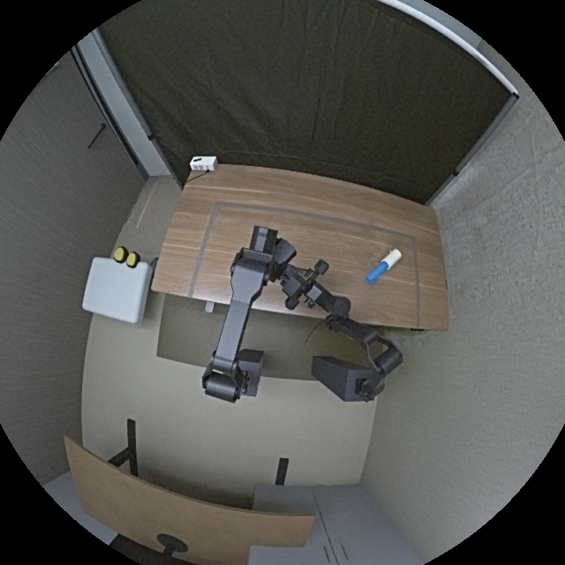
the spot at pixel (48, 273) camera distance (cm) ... 89.7
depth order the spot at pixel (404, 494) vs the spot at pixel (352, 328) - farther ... spot at pixel (404, 494)
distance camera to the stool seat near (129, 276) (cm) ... 116.1
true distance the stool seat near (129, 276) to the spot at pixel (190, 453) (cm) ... 142.9
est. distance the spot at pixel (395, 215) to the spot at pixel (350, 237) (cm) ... 32.5
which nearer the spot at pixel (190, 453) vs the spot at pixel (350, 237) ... spot at pixel (350, 237)
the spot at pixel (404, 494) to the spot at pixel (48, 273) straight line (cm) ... 277.4
